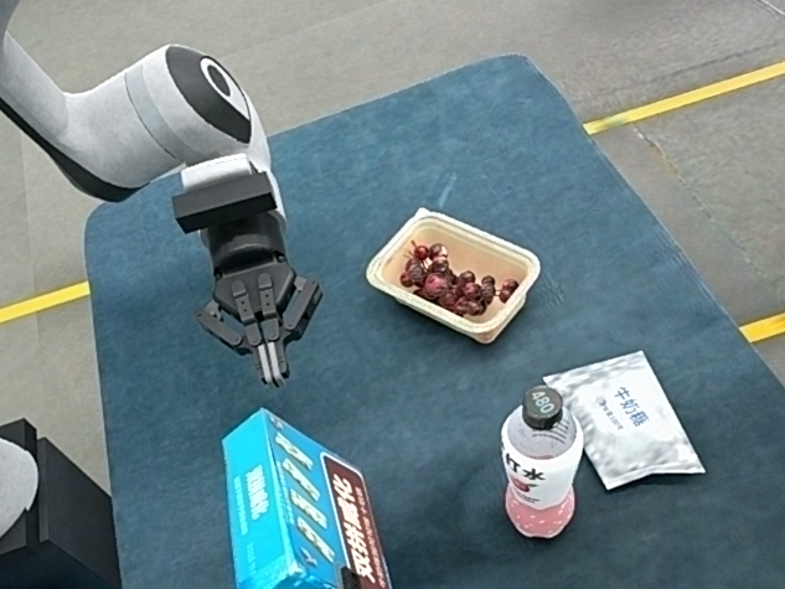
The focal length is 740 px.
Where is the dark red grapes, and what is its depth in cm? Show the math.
Location: (466, 288)
Edges: (408, 259), (492, 301)
Size in pixels = sqrt((492 - 408)^2 + (301 - 259)^2) = 94 px
True size ≈ 11.1 cm
Distance from the camera = focal length * true size / size in pixels = 740 * 11.1 / 94 = 87.4 cm
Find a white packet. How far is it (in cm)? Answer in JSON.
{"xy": [631, 438], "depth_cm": 73.3}
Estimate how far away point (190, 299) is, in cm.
97.8
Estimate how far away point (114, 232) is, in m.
1.08
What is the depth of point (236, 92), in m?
0.73
